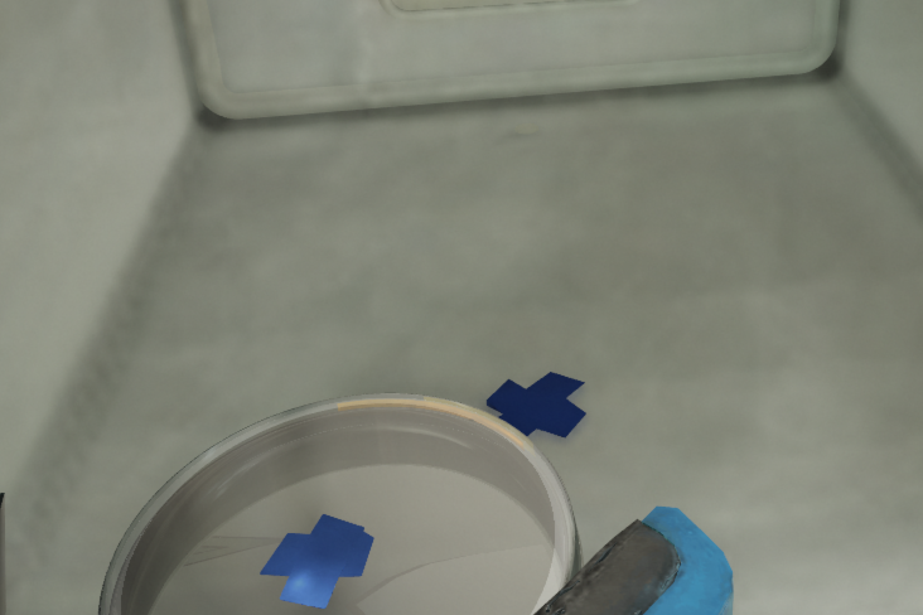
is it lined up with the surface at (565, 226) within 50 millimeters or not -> Yes
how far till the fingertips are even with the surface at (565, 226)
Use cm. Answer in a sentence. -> The approach-axis offset between the TCP and the surface at (565, 226) is 18.2 centimeters.
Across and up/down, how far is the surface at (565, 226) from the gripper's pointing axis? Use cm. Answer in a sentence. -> The sideways and vertical offset from the gripper's axis to the surface at (565, 226) is 1.4 centimeters to the right and 1.9 centimeters up.
